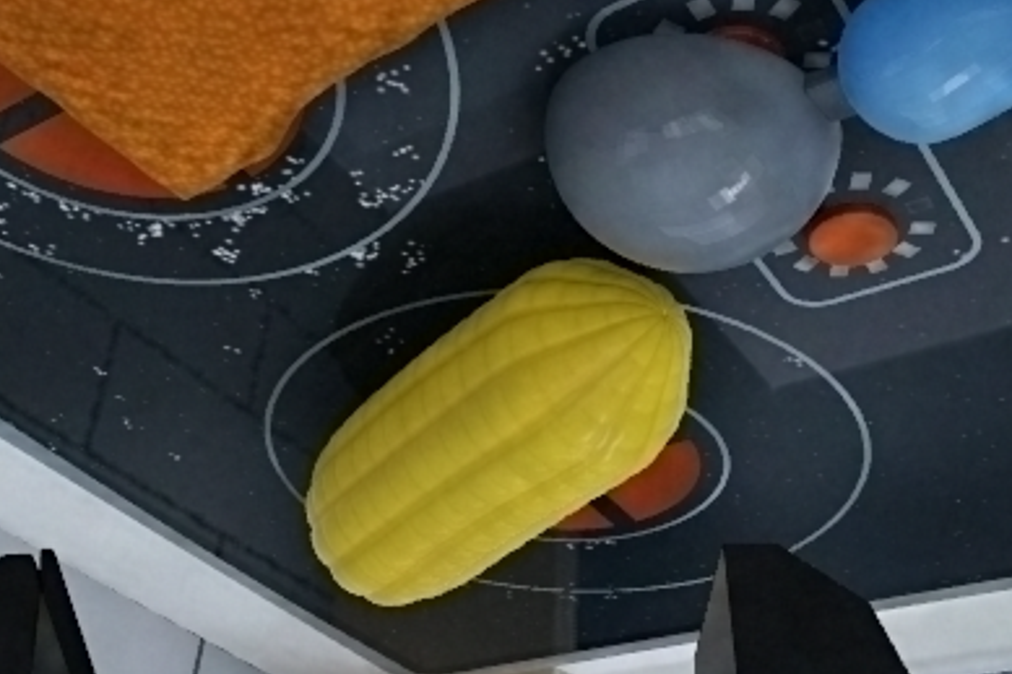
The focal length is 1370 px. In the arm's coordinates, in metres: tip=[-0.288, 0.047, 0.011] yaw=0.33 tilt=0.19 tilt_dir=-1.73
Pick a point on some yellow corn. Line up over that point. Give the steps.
Yellow corn: at (412, 506)
Where the gripper would land: (460, 41)
Gap right in the image ≈ -0.004 m
Gap up in the image ≈ -0.066 m
Image right, in the arm's axes = (cos(yaw), sin(yaw)) = (cos(0.33), sin(0.33)) = (0.946, 0.324)
Image up, in the arm's axes = (-sin(yaw), cos(yaw)) = (-0.324, 0.946)
Move = gap right × image right + gap up × image up = -0.004 × (0.946, 0.324) + (-0.066) × (-0.324, 0.946) = (0.018, -0.064) m
Target = tip + move = (-0.288, 0.047) + (0.018, -0.064) = (-0.270, -0.017) m
Distance to move = √(0.018² + (-0.064)²) = 0.066 m
Lined up before the move (within 0.02 m)? 0.066 ≥ 0.02, so no
